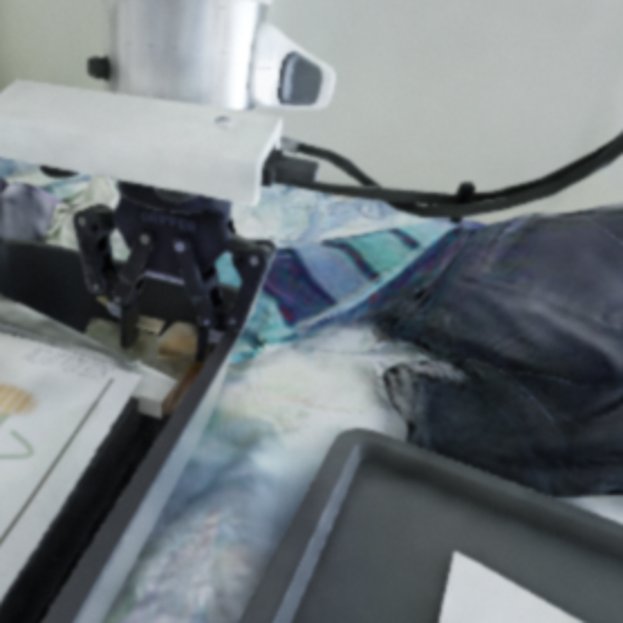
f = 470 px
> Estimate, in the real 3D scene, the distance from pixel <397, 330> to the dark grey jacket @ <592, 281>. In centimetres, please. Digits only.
18.1
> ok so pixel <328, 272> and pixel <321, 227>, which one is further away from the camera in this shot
pixel <321, 227>
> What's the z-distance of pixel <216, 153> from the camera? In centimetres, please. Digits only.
19.3
